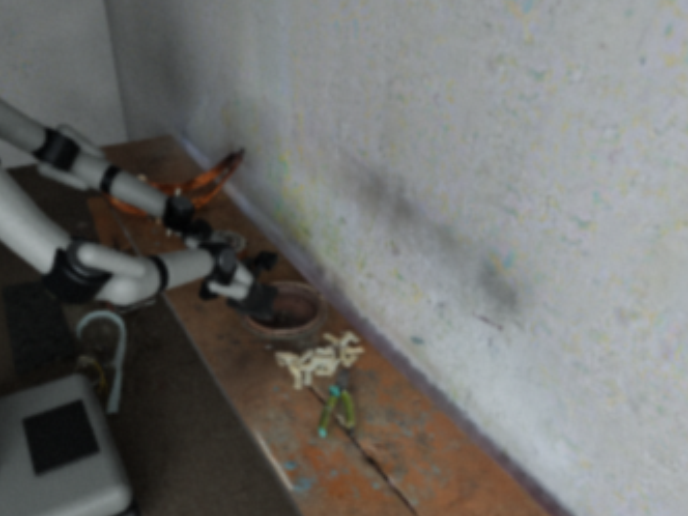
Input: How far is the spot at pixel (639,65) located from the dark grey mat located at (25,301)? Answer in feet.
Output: 6.9 ft
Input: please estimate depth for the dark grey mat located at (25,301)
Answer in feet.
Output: 6.8 ft
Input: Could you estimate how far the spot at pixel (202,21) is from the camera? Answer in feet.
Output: 6.1 ft
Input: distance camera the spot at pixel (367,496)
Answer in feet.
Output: 3.1 ft
